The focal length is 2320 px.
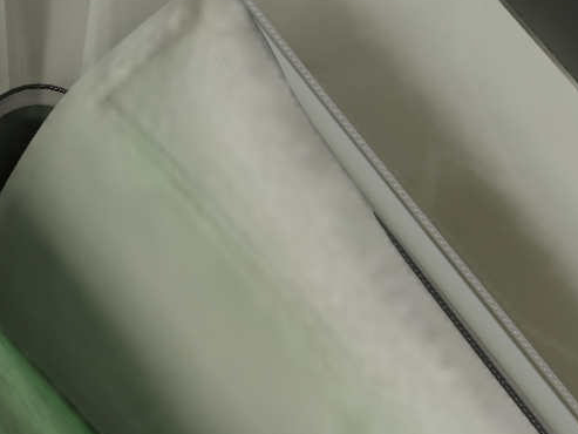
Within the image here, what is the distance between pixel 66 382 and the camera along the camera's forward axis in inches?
13.02

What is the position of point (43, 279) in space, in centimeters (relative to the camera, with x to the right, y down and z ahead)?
(-3.4, 0.9, 32.6)

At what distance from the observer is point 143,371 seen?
0.318 meters

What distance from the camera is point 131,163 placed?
12.14 inches

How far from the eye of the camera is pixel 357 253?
0.941 feet

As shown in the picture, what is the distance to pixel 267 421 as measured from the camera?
30.4 cm

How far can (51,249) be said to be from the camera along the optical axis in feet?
1.063

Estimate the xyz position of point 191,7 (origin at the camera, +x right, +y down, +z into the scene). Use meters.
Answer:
(-0.012, -0.027, 0.296)

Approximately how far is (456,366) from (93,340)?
2.46 inches

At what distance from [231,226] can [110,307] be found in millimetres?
29

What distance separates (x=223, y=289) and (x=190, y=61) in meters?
0.030

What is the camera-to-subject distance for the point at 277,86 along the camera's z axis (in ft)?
0.957

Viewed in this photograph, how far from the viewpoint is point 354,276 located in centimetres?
28.7

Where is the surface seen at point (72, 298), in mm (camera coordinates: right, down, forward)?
(-30, 11, 323)

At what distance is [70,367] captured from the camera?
0.328 metres
